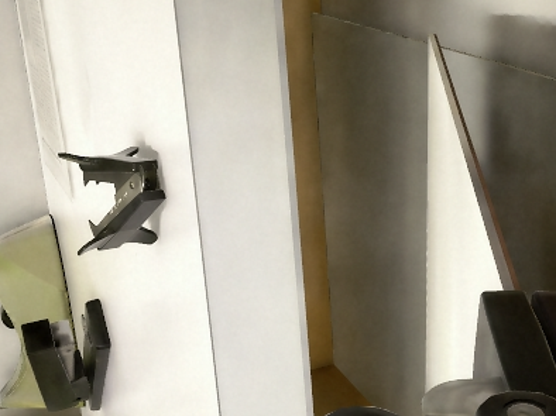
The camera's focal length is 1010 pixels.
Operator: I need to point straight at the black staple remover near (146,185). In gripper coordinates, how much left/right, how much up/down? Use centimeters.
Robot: 11.5 left / 5.7 down
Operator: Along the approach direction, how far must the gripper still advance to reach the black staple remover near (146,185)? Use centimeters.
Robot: 26.0
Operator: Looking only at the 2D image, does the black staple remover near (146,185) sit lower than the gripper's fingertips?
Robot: no
